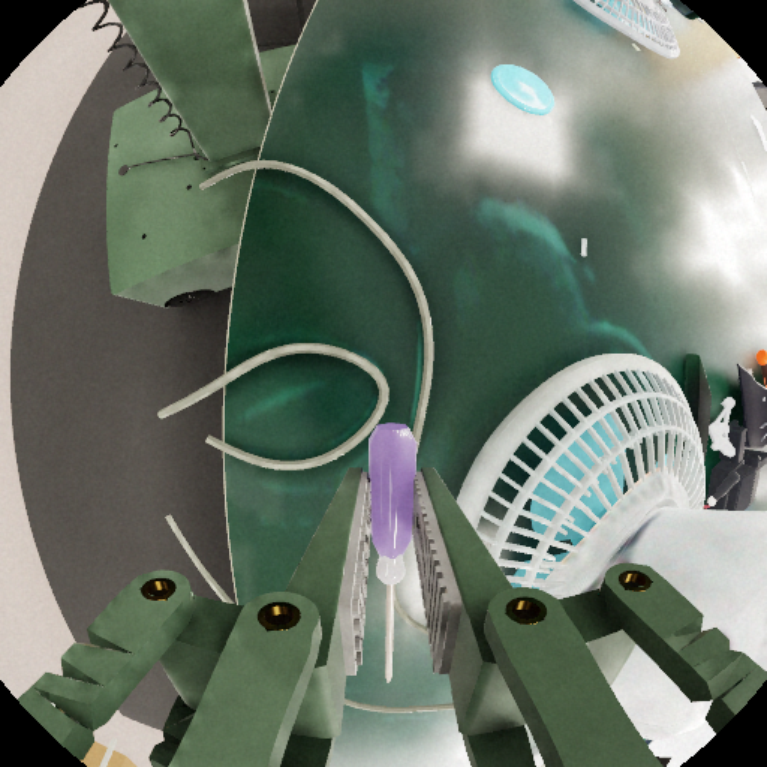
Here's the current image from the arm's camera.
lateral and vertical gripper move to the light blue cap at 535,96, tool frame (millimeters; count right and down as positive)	[105, -240]
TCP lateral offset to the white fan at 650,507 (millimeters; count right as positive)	131
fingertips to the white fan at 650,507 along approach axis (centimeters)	0.9
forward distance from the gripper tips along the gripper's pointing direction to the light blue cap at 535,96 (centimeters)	6.8
